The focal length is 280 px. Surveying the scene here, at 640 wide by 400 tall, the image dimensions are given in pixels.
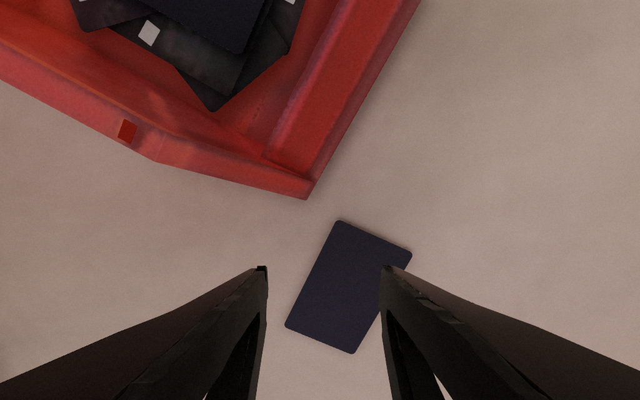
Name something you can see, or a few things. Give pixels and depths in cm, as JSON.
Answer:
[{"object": "dark navy card", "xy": [340, 275], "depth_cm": 18.4}]

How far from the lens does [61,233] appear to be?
7.27 inches

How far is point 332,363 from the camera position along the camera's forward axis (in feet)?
0.670

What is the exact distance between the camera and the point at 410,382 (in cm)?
6.7

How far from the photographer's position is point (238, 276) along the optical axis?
77 mm

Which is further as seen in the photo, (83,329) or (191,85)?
(83,329)

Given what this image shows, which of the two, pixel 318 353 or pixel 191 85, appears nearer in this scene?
pixel 191 85

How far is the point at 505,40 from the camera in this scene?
15.0 cm

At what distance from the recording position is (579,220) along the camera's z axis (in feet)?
0.568

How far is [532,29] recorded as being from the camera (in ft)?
0.487

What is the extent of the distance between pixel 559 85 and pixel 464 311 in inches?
6.73

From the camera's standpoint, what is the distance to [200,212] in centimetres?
17.8

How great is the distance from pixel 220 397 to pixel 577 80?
21.6 cm

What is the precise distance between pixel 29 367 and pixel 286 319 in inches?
7.91

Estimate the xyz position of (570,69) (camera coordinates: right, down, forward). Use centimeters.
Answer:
(13.5, -7.0, 15.3)

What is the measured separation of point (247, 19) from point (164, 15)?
44 millimetres

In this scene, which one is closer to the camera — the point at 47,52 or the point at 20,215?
the point at 47,52

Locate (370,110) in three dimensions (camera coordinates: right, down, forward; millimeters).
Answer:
(29, -50, 161)
